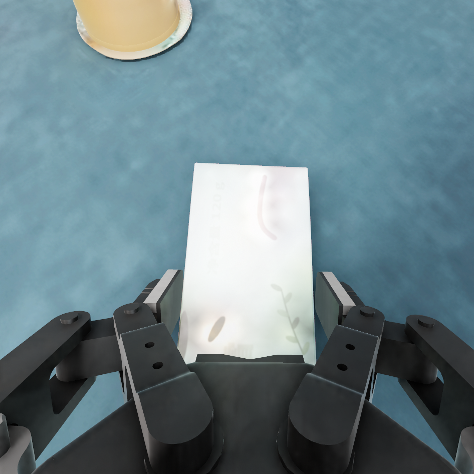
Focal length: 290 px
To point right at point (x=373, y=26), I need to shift 10.2 cm right and 17.2 cm up.
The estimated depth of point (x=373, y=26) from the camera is 23.9 cm.
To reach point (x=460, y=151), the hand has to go right.
